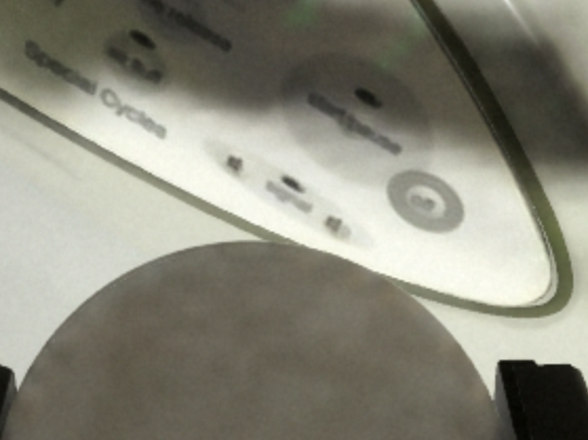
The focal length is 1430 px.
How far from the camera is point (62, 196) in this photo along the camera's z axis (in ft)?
1.28

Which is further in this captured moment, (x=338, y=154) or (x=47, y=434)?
(x=338, y=154)

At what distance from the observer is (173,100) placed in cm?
33.9

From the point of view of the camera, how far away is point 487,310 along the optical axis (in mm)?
338

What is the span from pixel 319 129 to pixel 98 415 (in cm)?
21.4

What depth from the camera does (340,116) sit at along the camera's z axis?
317 mm

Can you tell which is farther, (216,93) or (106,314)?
(216,93)

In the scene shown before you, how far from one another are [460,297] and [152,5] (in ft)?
0.33

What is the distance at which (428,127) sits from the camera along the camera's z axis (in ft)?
1.01

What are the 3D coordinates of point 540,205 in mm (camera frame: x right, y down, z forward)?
(53, -3, 307)

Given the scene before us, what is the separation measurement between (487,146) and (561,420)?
19.1cm

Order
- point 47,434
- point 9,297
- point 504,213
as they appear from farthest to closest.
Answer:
point 9,297, point 504,213, point 47,434

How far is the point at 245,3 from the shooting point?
30.8cm

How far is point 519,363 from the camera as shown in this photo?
12.3 centimetres

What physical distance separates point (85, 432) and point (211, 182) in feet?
0.80

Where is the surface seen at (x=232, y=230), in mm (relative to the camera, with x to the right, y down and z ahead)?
(-16, 3, 364)

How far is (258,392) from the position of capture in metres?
0.12

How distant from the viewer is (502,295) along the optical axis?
1.092 feet

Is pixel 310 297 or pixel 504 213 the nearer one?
pixel 310 297

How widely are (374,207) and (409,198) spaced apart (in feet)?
0.04

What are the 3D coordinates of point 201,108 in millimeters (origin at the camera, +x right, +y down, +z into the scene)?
(-22, -26, 337)

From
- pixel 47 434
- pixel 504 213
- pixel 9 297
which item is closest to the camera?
pixel 47 434
